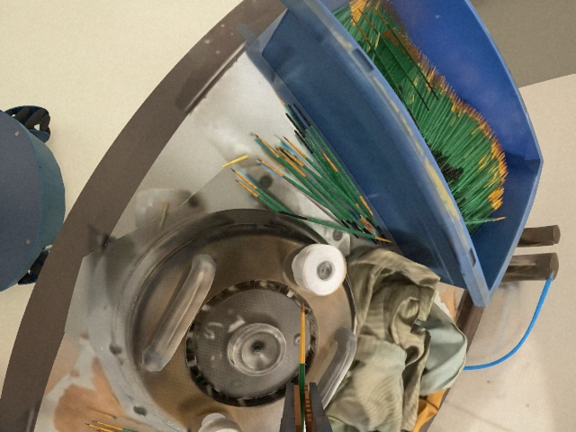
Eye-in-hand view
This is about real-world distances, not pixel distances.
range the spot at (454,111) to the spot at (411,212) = 216 millimeters
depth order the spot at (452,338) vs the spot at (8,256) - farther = the spot at (8,256)
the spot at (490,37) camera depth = 316 millimeters
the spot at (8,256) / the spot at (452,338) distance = 955 millimeters
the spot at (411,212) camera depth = 322 millimeters
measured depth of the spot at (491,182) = 358 millimeters
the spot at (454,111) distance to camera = 395 millimeters
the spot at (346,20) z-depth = 339 millimeters
